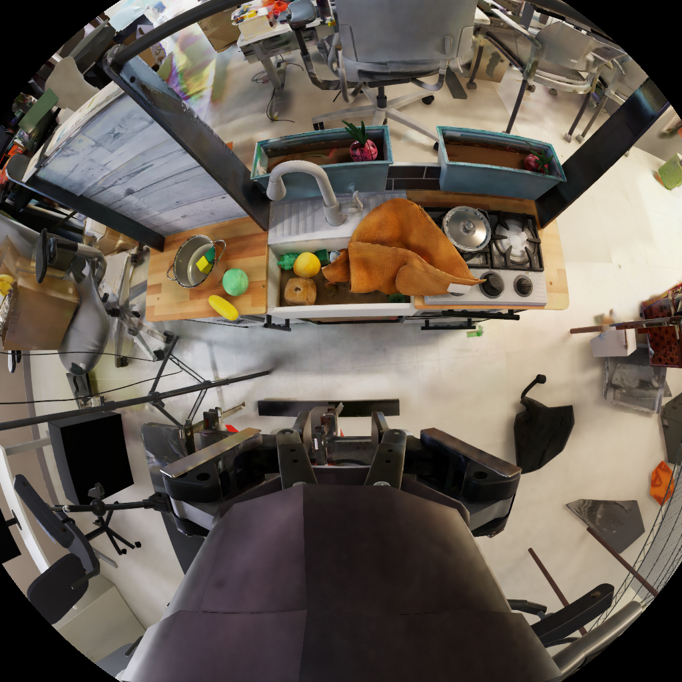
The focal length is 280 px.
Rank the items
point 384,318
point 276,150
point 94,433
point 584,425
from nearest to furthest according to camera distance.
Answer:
1. point 276,150
2. point 384,318
3. point 584,425
4. point 94,433

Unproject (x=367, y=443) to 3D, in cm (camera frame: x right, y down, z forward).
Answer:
(4.5, 16.9, 44.1)

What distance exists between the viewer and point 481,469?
90 mm

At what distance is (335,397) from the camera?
3.816 ft

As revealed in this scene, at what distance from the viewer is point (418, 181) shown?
0.525 meters

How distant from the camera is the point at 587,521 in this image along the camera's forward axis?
0.911 meters

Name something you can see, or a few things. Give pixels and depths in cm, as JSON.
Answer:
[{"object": "planter box", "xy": [499, 168], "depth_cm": 37.6}, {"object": "orange cloth", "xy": [398, 243], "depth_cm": 57.3}, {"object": "grey faucet spout", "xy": [294, 166], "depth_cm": 38.0}, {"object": "steel lid", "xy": [459, 232], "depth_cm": 48.7}, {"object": "office chair", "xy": [377, 28], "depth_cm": 44.8}]

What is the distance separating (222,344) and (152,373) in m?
0.521

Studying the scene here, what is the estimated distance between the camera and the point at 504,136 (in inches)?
14.85

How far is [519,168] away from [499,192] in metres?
0.077

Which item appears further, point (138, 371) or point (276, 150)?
point (138, 371)

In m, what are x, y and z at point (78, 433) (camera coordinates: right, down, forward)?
(-1.456, 0.512, 1.007)

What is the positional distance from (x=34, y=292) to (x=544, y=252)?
1.613 meters

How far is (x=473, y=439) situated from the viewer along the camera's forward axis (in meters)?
1.072

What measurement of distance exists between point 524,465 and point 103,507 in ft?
4.770

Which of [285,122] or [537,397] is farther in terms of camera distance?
[285,122]

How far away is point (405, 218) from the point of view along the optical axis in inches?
21.02

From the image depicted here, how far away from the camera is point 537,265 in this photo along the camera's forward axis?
1.668 ft
